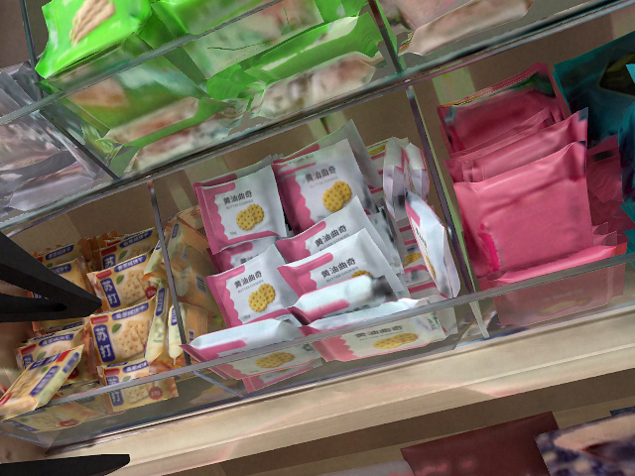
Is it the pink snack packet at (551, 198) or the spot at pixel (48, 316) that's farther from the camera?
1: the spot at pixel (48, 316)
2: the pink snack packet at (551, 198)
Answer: 2
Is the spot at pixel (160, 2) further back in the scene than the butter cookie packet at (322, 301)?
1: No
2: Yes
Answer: 1
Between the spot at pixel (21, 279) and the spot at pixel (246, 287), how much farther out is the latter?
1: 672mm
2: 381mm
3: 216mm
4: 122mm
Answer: 3
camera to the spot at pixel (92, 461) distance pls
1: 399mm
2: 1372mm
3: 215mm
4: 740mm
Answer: 3
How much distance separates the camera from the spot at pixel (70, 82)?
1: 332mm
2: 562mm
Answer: 1
